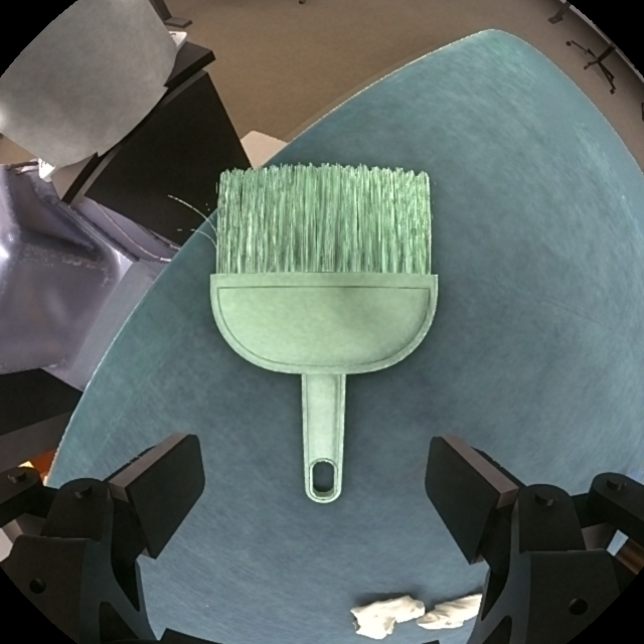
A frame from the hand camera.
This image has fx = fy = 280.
[request] What depth would a depth sensor at the camera report for the green brush at (375, 311) in millimeters? Number only.
[reply] 136
[request] What depth would a depth sensor at the camera report for pixel (216, 599) in millimeters? Number only.
[reply] 146
[request] What depth would a depth sensor at the camera report for the white paper scrap at (382, 624) in millimeters? Number only.
[reply] 127
[request] What depth would a depth sensor at the camera report for pixel (247, 508) in millimeters? Number only.
[reply] 145
[request] What depth would a depth sensor at the camera report for pixel (149, 203) in millimeters? Number only.
[reply] 224
[request] What depth would a depth sensor at the camera report for pixel (607, 426) in millimeters? Number only.
[reply] 143
[request] Is it pixel (415, 602) or pixel (434, 444) that's farther from the camera?
[reply] pixel (415, 602)
[request] For this image, determine the depth of pixel (440, 140). I need it in millimeters. Number only.
[reply] 143
